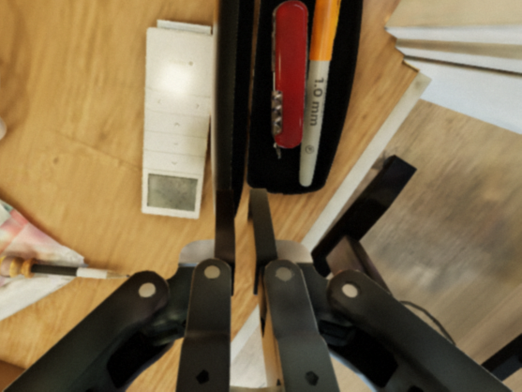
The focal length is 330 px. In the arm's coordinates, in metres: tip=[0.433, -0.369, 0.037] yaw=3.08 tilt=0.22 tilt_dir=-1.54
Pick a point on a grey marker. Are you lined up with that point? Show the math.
Grey marker: at (312, 134)
Spot straight below the gripper: (236, 141)
Offset right in the image ~ 0.051 m
Offset up in the image ~ 0.006 m
Image right, in the arm's axes = (cos(yaw), sin(yaw)) = (cos(3.08), sin(3.08)) = (-0.998, 0.062)
Image up, in the arm's axes = (-sin(yaw), cos(yaw)) = (-0.062, -0.998)
Move = offset right * image right + offset up * image up = 0.051 * (-0.998, 0.062) + 0.006 * (-0.062, -0.998) = (-0.051, -0.003) m
Target = tip + move = (0.433, -0.369) + (-0.051, -0.003) = (0.382, -0.372) m
Length of the move = sqrt((-0.051)**2 + (-0.003)**2) = 0.051 m
Lined up (within 0.02 m)? 0.051 >= 0.02, so no
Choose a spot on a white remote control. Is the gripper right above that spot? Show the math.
White remote control: at (163, 153)
Spot straight below the gripper: (236, 141)
Offset right in the image ~ -0.050 m
Offset up in the image ~ -0.007 m
Image right, in the arm's axes = (cos(yaw), sin(yaw)) = (cos(3.08), sin(3.08)) = (-0.998, 0.062)
Image up, in the arm's axes = (-sin(yaw), cos(yaw)) = (-0.062, -0.998)
Move = offset right * image right + offset up * image up = -0.050 * (-0.998, 0.062) + (-0.007) * (-0.062, -0.998) = (0.050, 0.004) m
Target = tip + move = (0.433, -0.369) + (0.050, 0.004) = (0.483, -0.365) m
Length of the move = sqrt(0.050**2 + 0.004**2) = 0.050 m
Lined up (within 0.02 m)? 0.050 >= 0.02, so no
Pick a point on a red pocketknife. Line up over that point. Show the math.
Red pocketknife: at (290, 58)
Spot straight below the gripper: (236, 141)
Offset right in the image ~ 0.031 m
Offset up in the image ~ 0.055 m
Image right, in the arm's axes = (cos(yaw), sin(yaw)) = (cos(3.08), sin(3.08)) = (-0.998, 0.062)
Image up, in the arm's axes = (-sin(yaw), cos(yaw)) = (-0.062, -0.998)
Move = offset right * image right + offset up * image up = 0.031 * (-0.998, 0.062) + 0.055 * (-0.062, -0.998) = (-0.034, -0.053) m
Target = tip + move = (0.433, -0.369) + (-0.034, -0.053) = (0.399, -0.422) m
Length of the move = sqrt((-0.034)**2 + (-0.053)**2) = 0.063 m
Lined up to begin with (within 0.02 m)? 0.063 >= 0.02, so no
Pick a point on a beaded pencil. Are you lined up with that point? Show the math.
Beaded pencil: at (4, 266)
Spot straight below the gripper: (236, 141)
Offset right in the image ~ -0.182 m
Offset up in the image ~ -0.103 m
Image right, in the arm's axes = (cos(yaw), sin(yaw)) = (cos(3.08), sin(3.08)) = (-0.998, 0.062)
Image up, in the arm's axes = (-sin(yaw), cos(yaw)) = (-0.062, -0.998)
Move = offset right * image right + offset up * image up = -0.182 * (-0.998, 0.062) + (-0.103) * (-0.062, -0.998) = (0.188, 0.092) m
Target = tip + move = (0.433, -0.369) + (0.188, 0.092) = (0.621, -0.277) m
Length of the move = sqrt(0.188**2 + 0.092**2) = 0.209 m
Lined up (within 0.02 m)? 0.209 >= 0.02, so no
